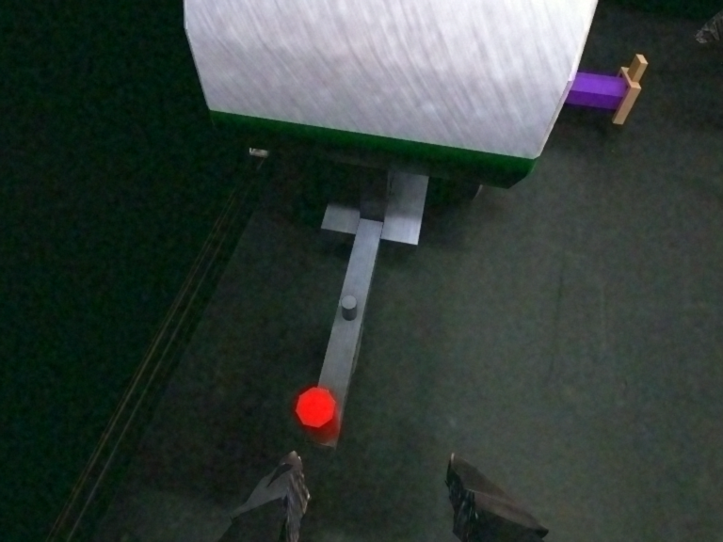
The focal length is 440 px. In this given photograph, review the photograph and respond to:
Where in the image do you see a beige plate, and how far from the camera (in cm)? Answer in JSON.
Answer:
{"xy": [628, 74], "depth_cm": 43.5}

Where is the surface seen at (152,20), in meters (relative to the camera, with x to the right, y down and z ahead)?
(-0.130, -0.156, 0.272)

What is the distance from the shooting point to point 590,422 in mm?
336

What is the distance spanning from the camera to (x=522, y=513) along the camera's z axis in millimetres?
124

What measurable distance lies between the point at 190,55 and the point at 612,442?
42.3cm

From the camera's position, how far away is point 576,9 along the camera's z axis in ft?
0.535

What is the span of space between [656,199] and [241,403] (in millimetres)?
442

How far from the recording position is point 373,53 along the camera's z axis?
0.589 ft

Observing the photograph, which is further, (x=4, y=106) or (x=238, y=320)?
(x=238, y=320)

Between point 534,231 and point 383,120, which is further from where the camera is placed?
point 534,231

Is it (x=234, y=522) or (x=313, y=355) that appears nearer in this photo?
(x=234, y=522)

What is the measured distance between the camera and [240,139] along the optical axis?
9.63 inches

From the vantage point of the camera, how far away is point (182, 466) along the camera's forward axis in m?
0.318

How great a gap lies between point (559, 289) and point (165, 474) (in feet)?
1.158

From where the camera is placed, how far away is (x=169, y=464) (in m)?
0.319

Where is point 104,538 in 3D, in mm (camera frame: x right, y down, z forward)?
(-173, 180, 295)

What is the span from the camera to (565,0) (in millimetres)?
163

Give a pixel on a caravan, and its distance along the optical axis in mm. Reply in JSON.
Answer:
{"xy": [360, 124], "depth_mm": 208}

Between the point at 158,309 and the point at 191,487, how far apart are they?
14.1cm
